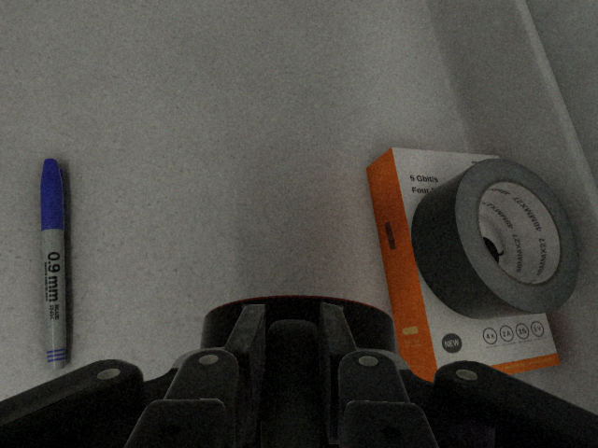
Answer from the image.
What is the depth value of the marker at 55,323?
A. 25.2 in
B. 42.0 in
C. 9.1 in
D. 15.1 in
C.

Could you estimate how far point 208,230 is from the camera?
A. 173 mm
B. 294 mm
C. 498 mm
B.

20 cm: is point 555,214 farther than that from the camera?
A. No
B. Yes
B.

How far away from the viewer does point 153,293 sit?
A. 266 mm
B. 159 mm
A.

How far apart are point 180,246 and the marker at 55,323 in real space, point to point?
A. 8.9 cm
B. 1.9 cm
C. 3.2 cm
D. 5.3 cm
A.

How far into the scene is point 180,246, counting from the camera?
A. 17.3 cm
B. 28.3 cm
B.

